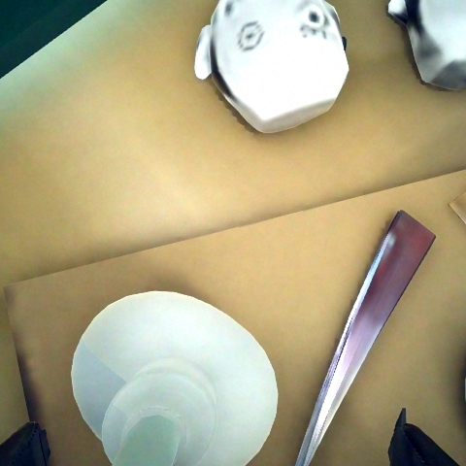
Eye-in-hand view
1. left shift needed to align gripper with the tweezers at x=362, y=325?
no
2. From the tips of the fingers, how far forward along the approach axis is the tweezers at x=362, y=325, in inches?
1.6 inches
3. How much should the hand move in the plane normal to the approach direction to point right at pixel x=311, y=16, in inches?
right: 1.1 inches / up: 3.5 inches
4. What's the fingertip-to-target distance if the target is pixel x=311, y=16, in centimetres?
13.1 centimetres
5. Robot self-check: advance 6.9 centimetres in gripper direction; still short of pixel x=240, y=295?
no
